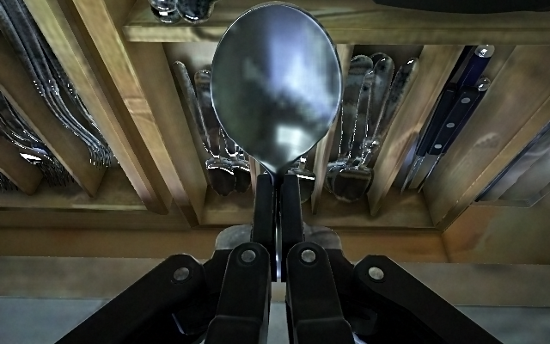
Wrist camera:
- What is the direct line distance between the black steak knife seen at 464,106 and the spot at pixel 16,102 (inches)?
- 13.8 inches.
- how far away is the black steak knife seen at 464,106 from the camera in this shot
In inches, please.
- 10.2 inches.
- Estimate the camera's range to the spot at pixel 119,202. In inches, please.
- 13.6 inches.
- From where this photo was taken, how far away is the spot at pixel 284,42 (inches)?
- 3.1 inches.
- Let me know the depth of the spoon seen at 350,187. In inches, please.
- 14.2 inches.
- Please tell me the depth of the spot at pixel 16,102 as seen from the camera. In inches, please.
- 9.4 inches.
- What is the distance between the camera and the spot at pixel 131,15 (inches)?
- 7.3 inches.
